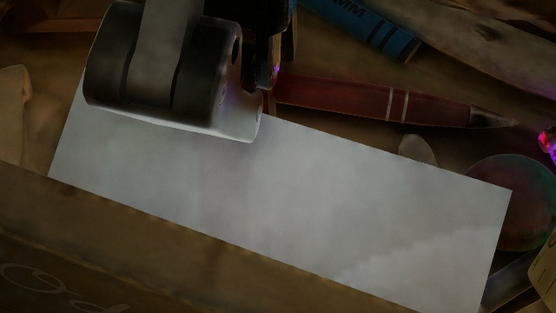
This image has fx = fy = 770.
Quick one: the spot at x=346, y=26 nearer the lens than the spot at x=62, y=164? Write 1 for yes and 0 for no.
0
Is the blue crayon seen at x=380, y=29 more distant from the camera than 0.2m? Write 1 for yes and 0 for no.
1
What depth would a depth sensor at the camera report for the spot at x=122, y=16?
0.154m
The red pen seen at x=381, y=107 is how far from the camera?
0.251m
